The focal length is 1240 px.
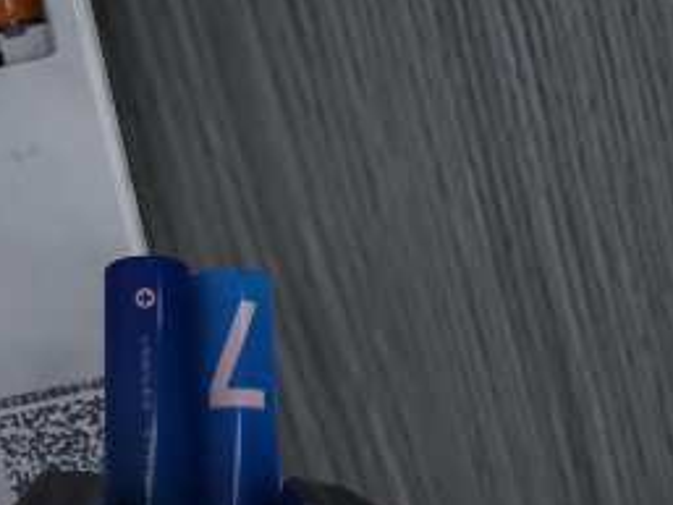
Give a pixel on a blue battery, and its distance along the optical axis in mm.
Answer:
[161, 349], 139 mm

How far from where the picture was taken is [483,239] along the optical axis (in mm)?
225

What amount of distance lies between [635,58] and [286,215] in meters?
0.07

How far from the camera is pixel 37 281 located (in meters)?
0.20

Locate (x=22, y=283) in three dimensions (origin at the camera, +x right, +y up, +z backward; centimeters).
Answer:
(-5.0, -0.5, -19.4)

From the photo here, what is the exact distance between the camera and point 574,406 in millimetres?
234

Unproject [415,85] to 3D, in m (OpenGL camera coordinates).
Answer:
(0.013, 0.029, -0.218)

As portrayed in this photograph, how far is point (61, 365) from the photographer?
19.8 centimetres

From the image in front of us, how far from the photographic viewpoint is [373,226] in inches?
8.74

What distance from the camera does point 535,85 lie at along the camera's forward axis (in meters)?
0.22

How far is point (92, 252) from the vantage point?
19.5cm

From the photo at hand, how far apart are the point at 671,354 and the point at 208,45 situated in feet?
0.33

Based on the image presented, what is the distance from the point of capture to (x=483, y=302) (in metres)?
0.23

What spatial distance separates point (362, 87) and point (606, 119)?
4.3cm
